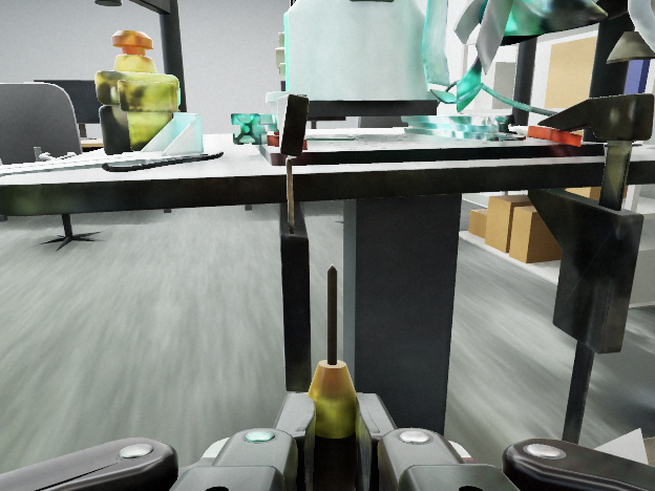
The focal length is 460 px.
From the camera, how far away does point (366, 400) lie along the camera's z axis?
109 millimetres

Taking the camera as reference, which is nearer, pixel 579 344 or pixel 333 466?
pixel 333 466

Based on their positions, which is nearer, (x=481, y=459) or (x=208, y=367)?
(x=481, y=459)

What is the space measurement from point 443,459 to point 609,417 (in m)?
1.546

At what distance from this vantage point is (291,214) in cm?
27.7

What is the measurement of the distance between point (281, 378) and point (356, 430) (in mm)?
1466

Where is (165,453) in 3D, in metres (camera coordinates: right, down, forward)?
(-0.024, 0.031, 0.069)

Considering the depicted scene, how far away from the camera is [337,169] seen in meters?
0.311

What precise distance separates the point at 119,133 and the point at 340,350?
1.393 meters

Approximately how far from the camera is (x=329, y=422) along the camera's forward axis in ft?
0.358

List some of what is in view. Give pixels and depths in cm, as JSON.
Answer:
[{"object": "loose cable tie", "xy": [130, 169], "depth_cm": 29.9}]

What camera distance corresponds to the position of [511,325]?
1.879 meters

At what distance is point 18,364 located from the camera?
1603 millimetres

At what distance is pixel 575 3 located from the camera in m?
0.378

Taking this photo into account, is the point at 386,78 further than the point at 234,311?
No

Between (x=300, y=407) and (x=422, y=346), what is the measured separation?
37.4cm

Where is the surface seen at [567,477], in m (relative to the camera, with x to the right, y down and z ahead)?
(0.032, 0.031, 0.062)

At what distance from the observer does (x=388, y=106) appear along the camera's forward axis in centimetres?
44.3
